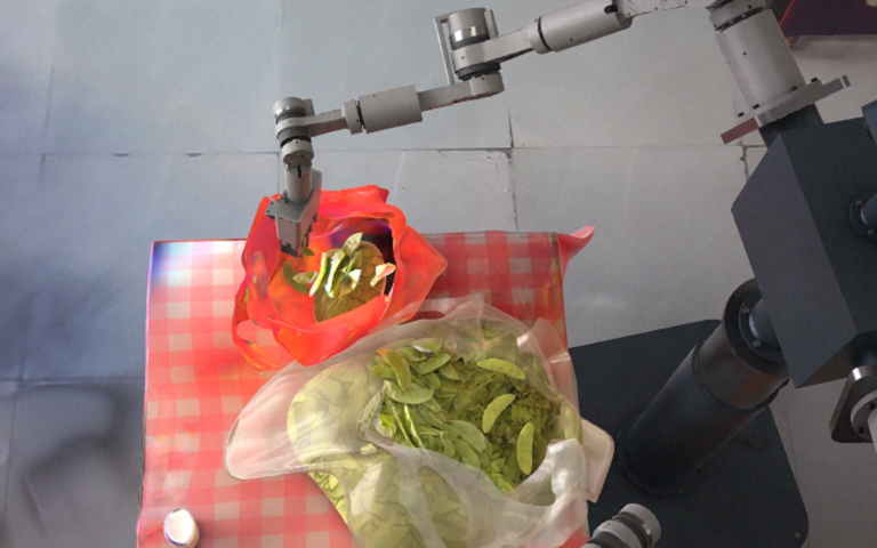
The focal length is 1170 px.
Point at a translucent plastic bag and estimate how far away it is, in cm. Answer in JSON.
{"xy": [378, 453], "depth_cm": 177.2}
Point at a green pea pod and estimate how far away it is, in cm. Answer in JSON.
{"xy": [490, 410], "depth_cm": 191.4}
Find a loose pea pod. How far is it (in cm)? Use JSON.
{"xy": [413, 400], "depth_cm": 186.2}
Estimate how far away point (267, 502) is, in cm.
190.1
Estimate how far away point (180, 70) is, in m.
3.066
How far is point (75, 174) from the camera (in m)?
2.933
